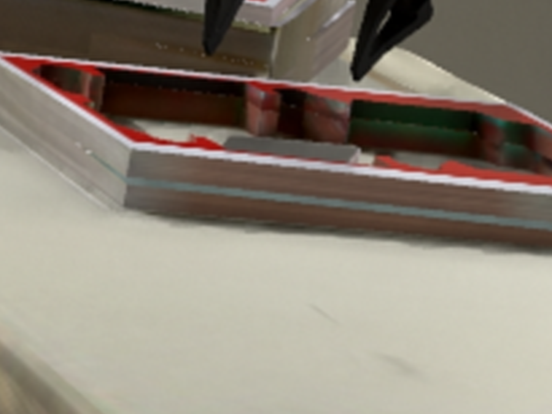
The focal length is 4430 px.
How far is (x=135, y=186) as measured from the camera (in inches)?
92.61

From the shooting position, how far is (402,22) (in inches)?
102.92

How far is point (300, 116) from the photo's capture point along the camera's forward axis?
2670 millimetres

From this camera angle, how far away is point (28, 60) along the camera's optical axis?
2614 mm

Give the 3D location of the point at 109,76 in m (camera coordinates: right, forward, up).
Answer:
(-0.099, 2.635, 0.078)

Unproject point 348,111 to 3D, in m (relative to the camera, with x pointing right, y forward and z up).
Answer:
(0.043, 2.651, 0.057)

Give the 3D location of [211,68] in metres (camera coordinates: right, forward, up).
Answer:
(-0.040, 2.736, 0.086)

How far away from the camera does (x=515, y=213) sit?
7.972 ft

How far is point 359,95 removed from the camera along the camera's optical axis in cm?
268.3

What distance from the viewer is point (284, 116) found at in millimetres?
2670

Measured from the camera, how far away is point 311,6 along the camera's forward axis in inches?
111.81

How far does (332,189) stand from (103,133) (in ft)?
0.42

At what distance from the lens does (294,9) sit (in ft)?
9.20
